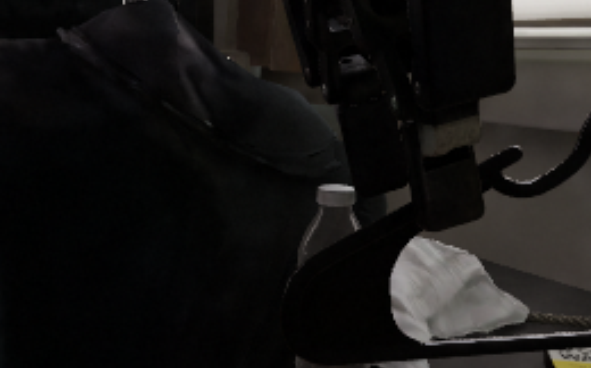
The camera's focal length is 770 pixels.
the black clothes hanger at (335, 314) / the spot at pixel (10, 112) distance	42.9 centimeters
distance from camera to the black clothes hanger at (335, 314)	28.8 centimeters
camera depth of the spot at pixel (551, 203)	150.8 centimeters
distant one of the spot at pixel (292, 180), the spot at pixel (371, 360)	the spot at pixel (292, 180)
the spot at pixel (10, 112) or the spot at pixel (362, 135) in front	the spot at pixel (362, 135)
